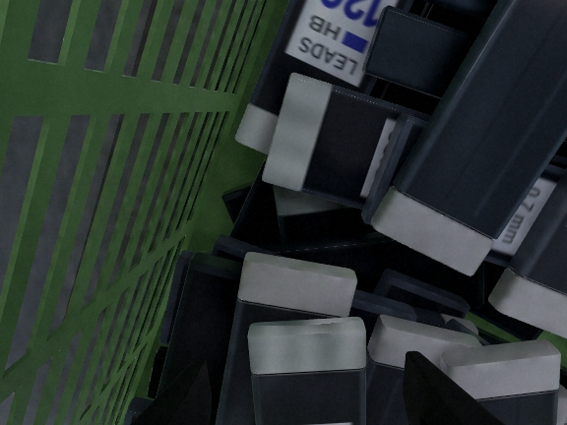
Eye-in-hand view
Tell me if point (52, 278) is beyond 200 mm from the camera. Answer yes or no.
No

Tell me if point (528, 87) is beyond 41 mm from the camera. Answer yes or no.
Yes

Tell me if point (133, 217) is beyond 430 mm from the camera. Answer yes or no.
No

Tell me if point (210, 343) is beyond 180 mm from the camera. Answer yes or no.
No

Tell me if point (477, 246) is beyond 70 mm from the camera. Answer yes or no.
Yes

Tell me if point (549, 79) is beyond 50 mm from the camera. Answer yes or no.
Yes

